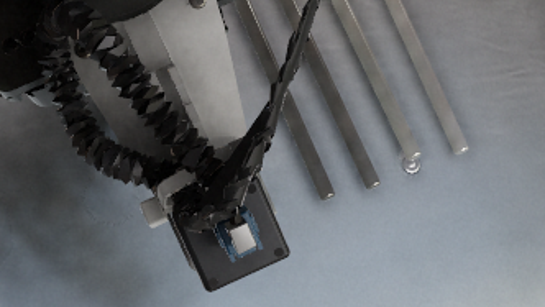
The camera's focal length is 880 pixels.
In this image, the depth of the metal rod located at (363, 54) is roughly 431mm.
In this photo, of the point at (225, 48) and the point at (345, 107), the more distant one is the point at (345, 107).
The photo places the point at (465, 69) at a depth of 453mm.
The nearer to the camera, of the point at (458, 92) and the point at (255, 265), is the point at (255, 265).
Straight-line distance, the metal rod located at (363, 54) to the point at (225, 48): 167mm.
